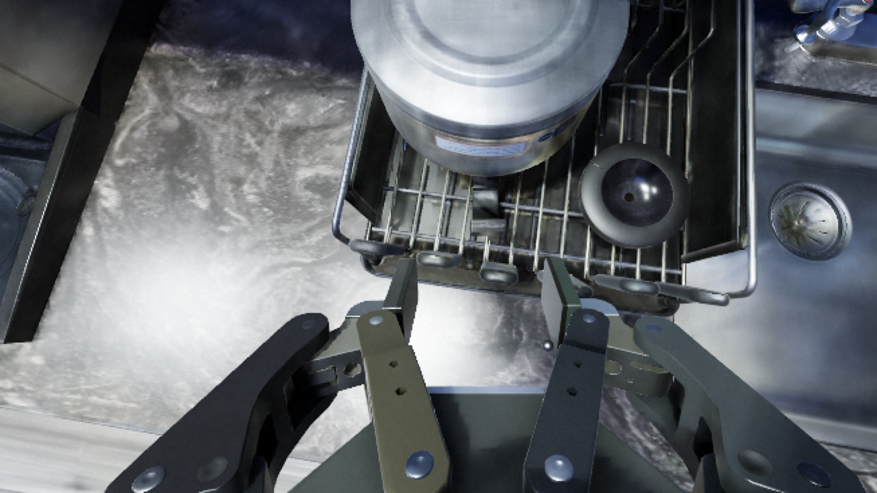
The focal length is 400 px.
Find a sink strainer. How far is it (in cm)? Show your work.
Location: (818, 226)
Opposite edges: (773, 221), (837, 221)
Apparent size = 837 - 773 = 64 px
Real size ~ 9.3 cm
Depth = focal length * real size / apparent size = 400 * 9.3 / 64 = 58.1 cm
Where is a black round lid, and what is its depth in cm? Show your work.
Location: (634, 206)
Opposite edges: (595, 156), (673, 234)
Apparent size = sqrt((673 - 595)**2 + (234 - 156)**2) = 110 px
Real size ~ 9.0 cm
Depth = focal length * real size / apparent size = 400 * 9.0 / 110 = 32.7 cm
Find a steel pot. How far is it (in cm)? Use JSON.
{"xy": [469, 11], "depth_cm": 22.9}
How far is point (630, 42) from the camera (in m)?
0.47
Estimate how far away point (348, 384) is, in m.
0.12
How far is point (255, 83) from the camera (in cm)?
47.5
